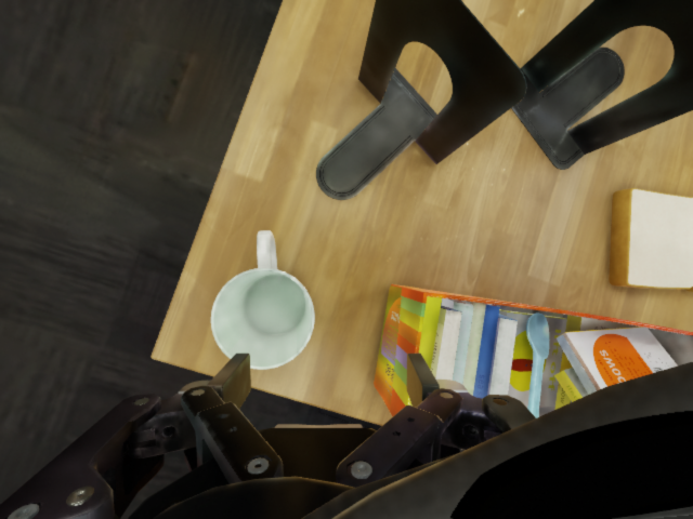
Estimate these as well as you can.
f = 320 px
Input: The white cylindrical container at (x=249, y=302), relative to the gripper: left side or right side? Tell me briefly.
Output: Left, no doubt.
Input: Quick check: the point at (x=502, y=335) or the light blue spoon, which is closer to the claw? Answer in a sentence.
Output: I'd say the point at (x=502, y=335).
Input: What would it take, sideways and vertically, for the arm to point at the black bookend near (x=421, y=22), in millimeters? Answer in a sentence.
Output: It needs 58 mm to the right and 212 mm up.
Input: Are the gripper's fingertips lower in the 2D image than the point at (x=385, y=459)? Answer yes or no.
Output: No.
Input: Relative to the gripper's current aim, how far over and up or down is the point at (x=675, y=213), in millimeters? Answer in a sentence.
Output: You'd go 364 mm to the right and 96 mm up.
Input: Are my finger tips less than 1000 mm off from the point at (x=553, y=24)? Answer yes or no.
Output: Yes
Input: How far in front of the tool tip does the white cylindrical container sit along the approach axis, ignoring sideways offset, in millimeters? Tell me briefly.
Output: Around 125 mm to go.
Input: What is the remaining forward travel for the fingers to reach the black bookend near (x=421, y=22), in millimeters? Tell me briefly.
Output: 43 mm.
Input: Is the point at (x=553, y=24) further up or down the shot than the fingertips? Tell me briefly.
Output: In the shot, the point at (x=553, y=24) appears further up.
